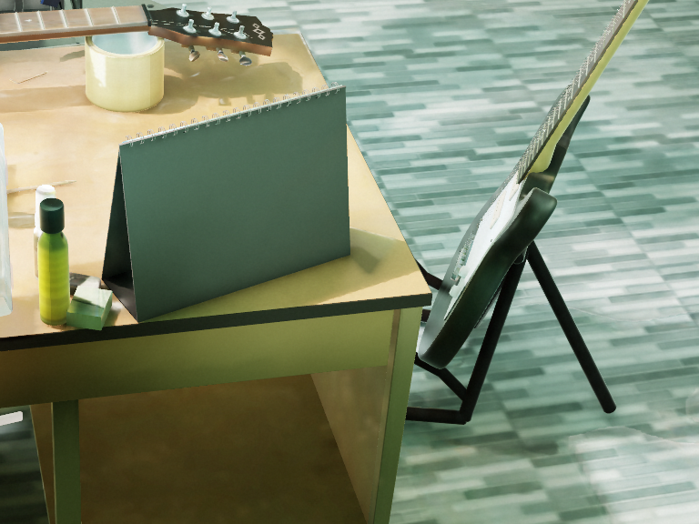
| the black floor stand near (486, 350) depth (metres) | 2.42 |
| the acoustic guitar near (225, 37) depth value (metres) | 1.97 |
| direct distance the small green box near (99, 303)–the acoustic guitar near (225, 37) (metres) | 0.47 |
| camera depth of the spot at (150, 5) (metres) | 2.73 |
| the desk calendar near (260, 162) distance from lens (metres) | 1.65 |
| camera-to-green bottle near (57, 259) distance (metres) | 1.57 |
